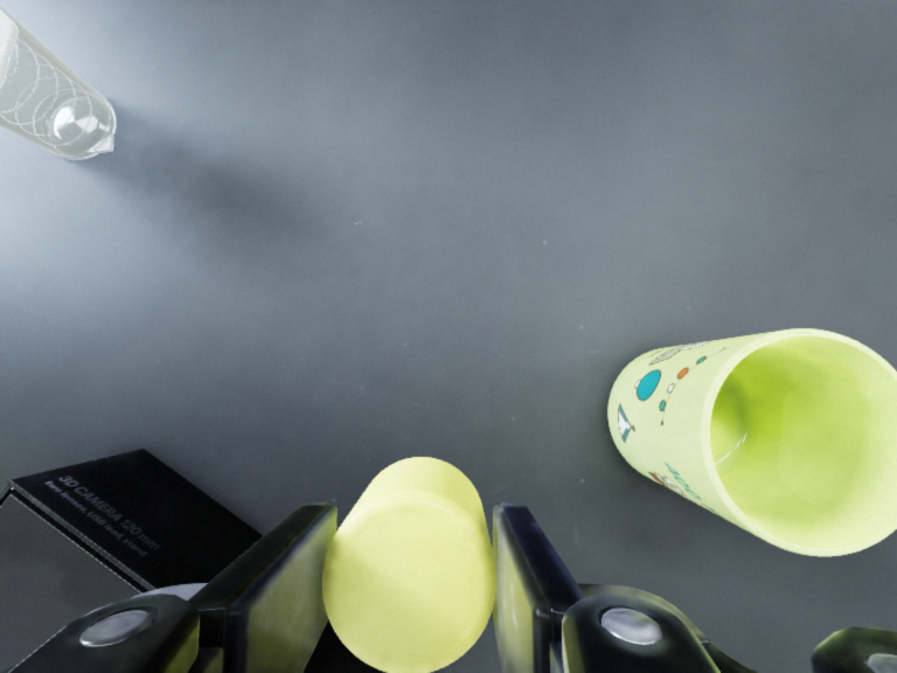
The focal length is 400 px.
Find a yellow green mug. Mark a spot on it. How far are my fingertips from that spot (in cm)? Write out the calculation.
Where the fingertips would meet: pixel (414, 553), depth ≈ 8.0 cm
Yellow green mug: pixel (816, 443), depth ≈ 19.0 cm
Ahead = object depth − fingertip depth = 19.0 − 8.0 = 11.0 cm
Right of the fingertips ≈ 18.2 cm
Down from the fingertips ≈ 0.8 cm
Straight-line distance = √(ahead² + right² + down²) = √(11.0² + 18.2² + 0.8²) = 21.3 cm
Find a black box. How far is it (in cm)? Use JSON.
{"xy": [145, 510], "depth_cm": 20.2}
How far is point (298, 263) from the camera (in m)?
0.257
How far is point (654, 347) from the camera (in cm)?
25.1
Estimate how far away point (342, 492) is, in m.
0.243
